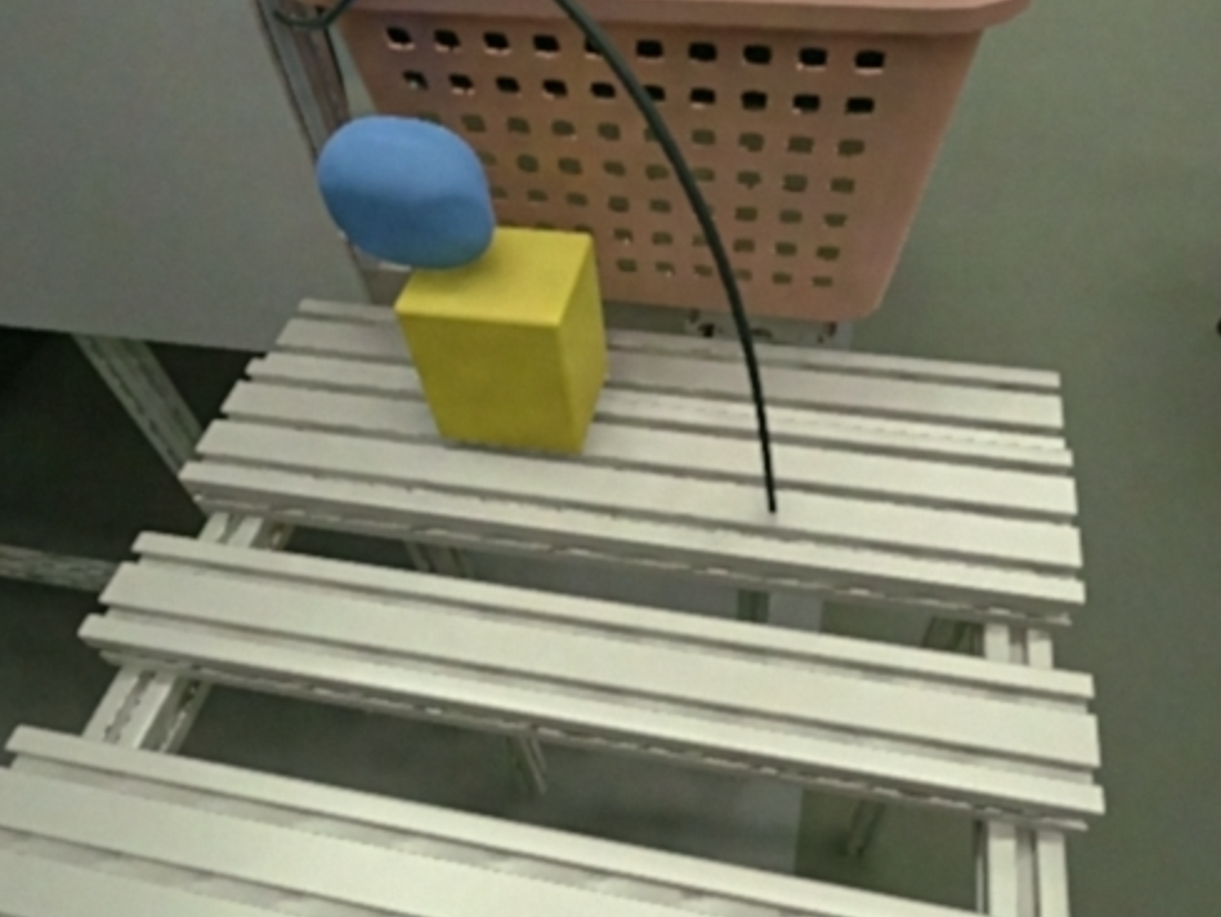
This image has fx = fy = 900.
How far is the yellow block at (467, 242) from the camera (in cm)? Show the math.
Actual size ~ 16.6 cm
Endpoints: (406, 119), (573, 453)
Apparent size = sqrt((573 - 406)**2 + (453 - 119)**2) = 373 px
Depth = focal length * actual size / apparent size = 900 * 16.6 / 373 = 40.1 cm
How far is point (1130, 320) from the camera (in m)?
1.575
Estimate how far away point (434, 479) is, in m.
0.460
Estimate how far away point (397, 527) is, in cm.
46.8
